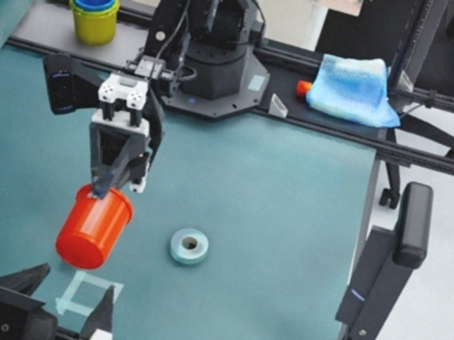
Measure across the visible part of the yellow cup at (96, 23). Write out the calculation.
Real span ≈ 7.1 cm
Opposite edges: (74, 23), (115, 23)
Span in the image = 115 - 74 = 41 px
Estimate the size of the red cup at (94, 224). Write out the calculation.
Real span ≈ 8.8 cm
Opposite edges: (76, 267), (112, 187)
Span in the image = sqrt((112 - 76)^2 + (267 - 187)^2) = 88 px
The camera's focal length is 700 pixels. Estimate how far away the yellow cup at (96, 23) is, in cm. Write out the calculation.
Distance from the camera = focal length * real span / span in the image = 700 * 7.1 / 41 = 121.2 cm
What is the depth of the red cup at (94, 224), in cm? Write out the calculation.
Distance from the camera = focal length * real span / span in the image = 700 * 8.8 / 88 = 70.0 cm
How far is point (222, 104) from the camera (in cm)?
116.3
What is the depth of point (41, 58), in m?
1.195
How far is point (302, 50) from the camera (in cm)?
133.3
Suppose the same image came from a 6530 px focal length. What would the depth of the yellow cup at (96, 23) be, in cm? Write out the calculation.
Distance from the camera = focal length * real span / span in the image = 6530 * 7.1 / 41 = 1130.8 cm
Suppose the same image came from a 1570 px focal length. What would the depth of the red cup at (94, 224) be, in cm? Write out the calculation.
Distance from the camera = focal length * real span / span in the image = 1570 * 8.8 / 88 = 157.0 cm
